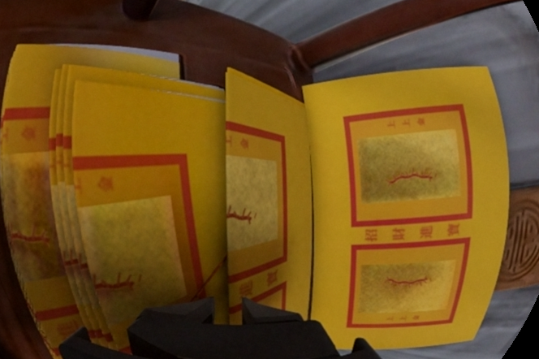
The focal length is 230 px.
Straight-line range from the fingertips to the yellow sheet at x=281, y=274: 2.7 in.
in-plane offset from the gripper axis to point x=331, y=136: 4.4 in right, then 5.4 in up.
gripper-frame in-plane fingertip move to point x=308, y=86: 3.5 in right, then 7.9 in up.
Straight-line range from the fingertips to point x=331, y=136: 7.7 in.
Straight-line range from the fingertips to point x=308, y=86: 9.4 in.
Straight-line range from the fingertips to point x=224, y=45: 8.5 in.
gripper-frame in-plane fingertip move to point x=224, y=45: 0.2 in left, then 8.4 in up.
